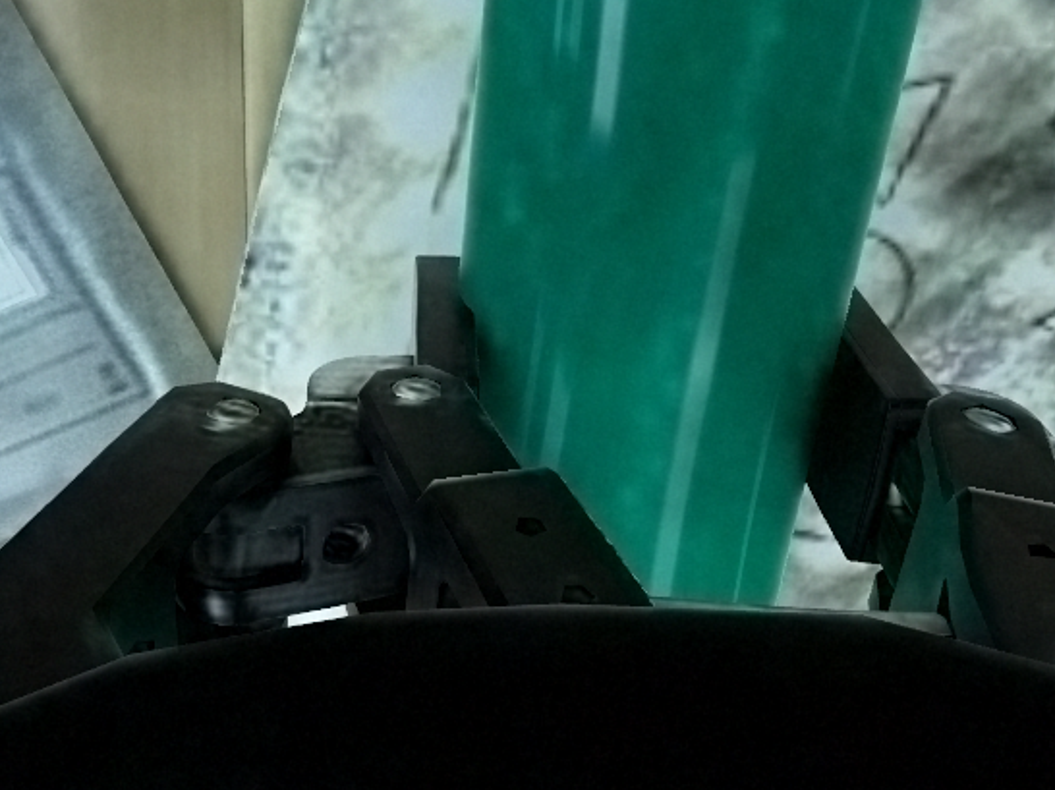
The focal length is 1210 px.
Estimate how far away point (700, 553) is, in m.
0.150
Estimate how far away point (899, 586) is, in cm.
12.1
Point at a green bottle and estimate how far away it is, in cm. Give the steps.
Pixel: (603, 140)
Endpoints: (475, 95), (876, 190)
Size in the image = sqrt((876 - 475)**2 + (190 - 95)**2) = 412 px
Physical size ~ 4.5 cm
Depth = focal length * physical size / size in the image = 1210 * 4.5 / 412 = 13.2 cm
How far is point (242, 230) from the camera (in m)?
0.368
